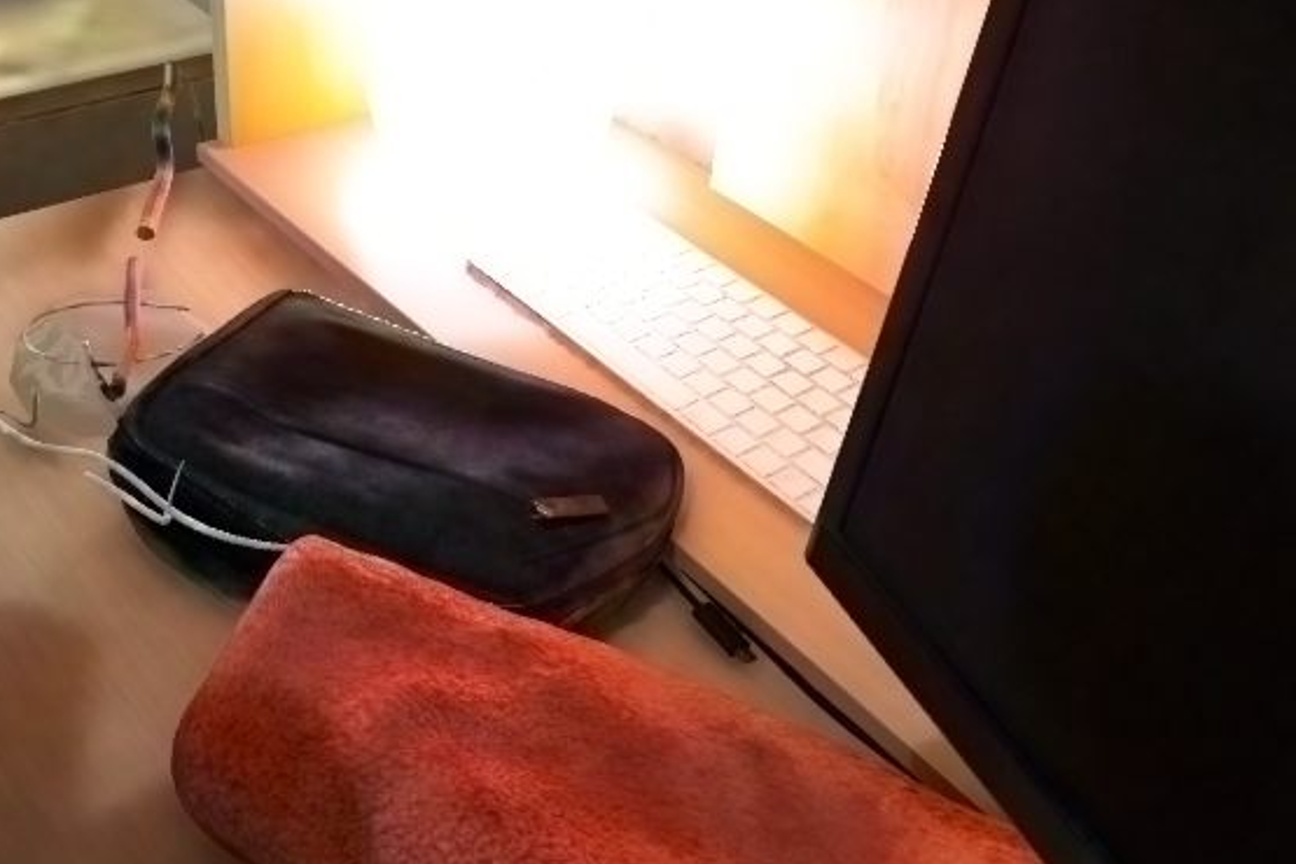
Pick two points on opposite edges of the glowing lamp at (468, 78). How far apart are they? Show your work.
Real size ≈ 14.1 cm
Endpoints: (366, 78), (616, 78)
Size in pixels = 616 - 366 = 250 px
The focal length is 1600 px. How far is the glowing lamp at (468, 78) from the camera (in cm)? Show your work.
Depth = focal length × real size / size in pixels = 1600 × 14.1 / 250 = 90.2 cm
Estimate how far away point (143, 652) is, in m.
0.65
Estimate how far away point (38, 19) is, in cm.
128.3
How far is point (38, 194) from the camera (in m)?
1.22
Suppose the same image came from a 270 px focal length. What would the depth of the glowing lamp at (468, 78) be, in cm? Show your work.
Depth = focal length × real size / size in pixels = 270 × 14.1 / 250 = 15.2 cm
